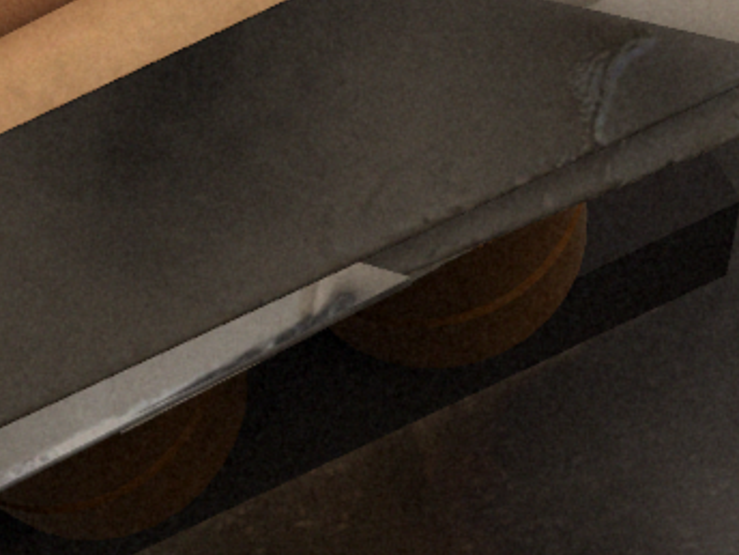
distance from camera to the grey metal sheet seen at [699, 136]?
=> 449 mm or so.
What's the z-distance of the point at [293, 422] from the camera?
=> Depth: 904 mm.
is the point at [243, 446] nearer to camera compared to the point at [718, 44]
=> No
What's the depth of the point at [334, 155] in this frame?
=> That's 461 mm.
